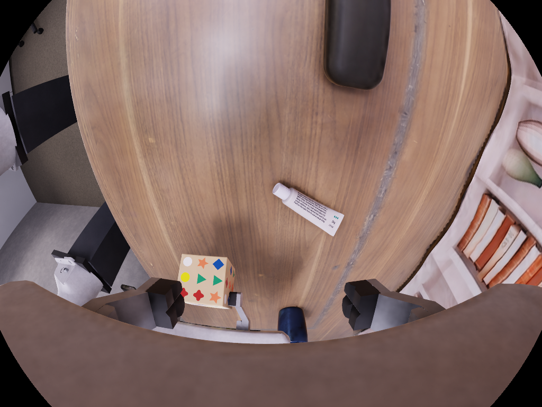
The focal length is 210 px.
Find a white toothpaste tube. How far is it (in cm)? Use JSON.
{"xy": [331, 225], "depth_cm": 30.1}
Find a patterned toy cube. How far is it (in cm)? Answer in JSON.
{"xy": [218, 272], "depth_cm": 21.2}
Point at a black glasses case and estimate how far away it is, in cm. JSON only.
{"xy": [363, 63], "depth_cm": 14.6}
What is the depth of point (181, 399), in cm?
1.9
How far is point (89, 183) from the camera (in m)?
1.252
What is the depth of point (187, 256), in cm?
22.1
